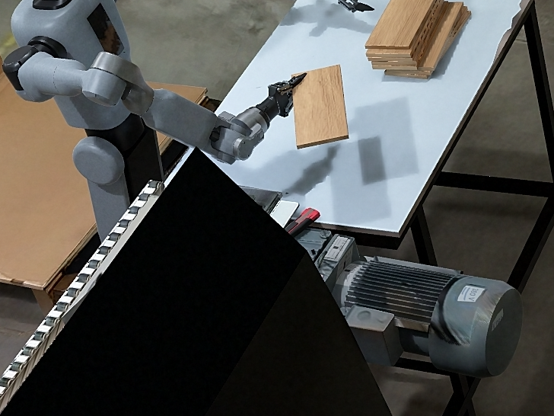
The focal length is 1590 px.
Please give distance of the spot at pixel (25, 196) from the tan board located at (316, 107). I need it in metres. 1.87
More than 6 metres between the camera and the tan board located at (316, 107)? no
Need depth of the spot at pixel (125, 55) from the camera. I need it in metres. 4.13
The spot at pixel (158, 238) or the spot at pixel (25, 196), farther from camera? spot at pixel (25, 196)
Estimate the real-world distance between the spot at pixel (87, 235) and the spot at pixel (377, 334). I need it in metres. 1.95
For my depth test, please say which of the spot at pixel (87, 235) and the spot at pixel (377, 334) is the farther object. spot at pixel (87, 235)
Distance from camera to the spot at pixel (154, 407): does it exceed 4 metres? no
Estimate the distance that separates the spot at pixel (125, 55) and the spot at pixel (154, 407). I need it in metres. 1.59
